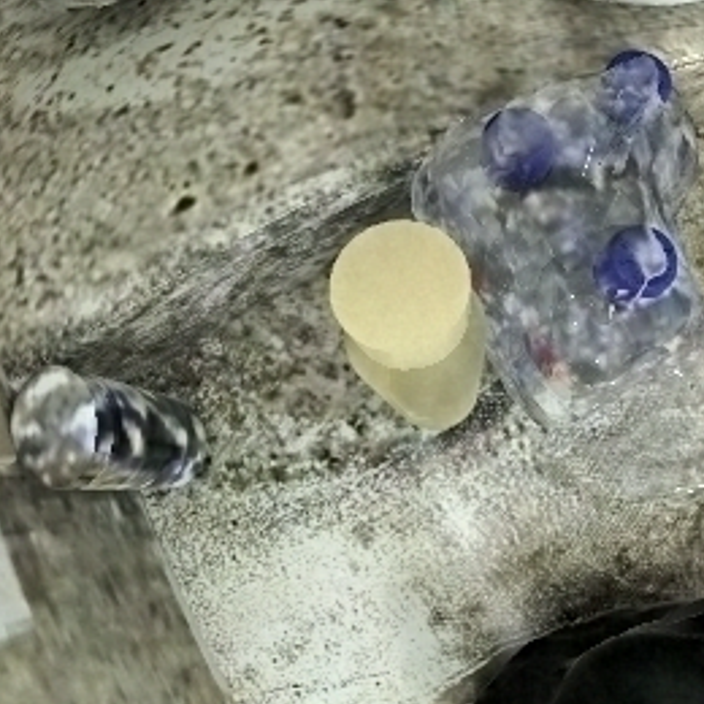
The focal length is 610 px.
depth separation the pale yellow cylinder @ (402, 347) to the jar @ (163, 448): 19.1cm
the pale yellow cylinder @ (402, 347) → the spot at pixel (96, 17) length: 38.6cm
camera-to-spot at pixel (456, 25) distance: 32.1cm
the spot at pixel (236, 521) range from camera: 41.2cm
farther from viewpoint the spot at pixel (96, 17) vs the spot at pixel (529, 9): The spot at pixel (96, 17)
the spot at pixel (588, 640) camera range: 30.8cm
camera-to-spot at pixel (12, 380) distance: 34.0cm
